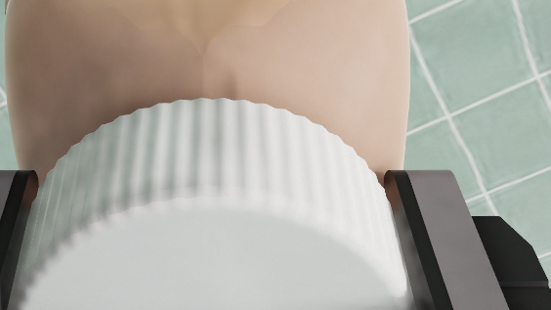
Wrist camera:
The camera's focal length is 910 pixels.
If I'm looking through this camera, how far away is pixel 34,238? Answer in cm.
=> Depth: 8.5 centimetres.
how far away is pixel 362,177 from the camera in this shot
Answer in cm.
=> Approximately 9.2 centimetres.
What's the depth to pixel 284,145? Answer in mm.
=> Approximately 86 millimetres.
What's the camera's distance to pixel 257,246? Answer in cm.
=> The depth is 8.1 centimetres.
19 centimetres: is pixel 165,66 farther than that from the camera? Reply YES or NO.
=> NO
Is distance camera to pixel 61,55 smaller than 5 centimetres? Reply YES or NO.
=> NO
